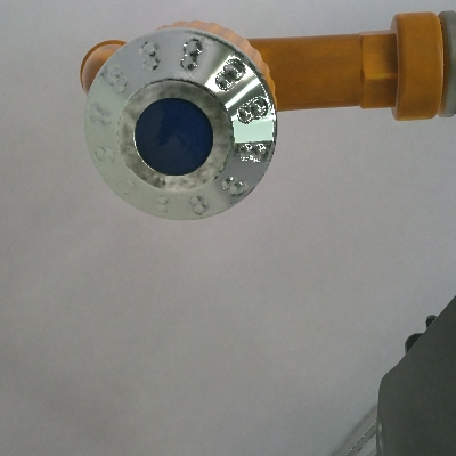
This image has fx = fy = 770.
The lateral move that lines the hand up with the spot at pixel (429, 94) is 6.7 centimeters right.
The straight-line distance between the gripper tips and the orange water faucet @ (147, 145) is 5.8 centimeters.
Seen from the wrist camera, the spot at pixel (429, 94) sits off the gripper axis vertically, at 2.7 centimeters up.
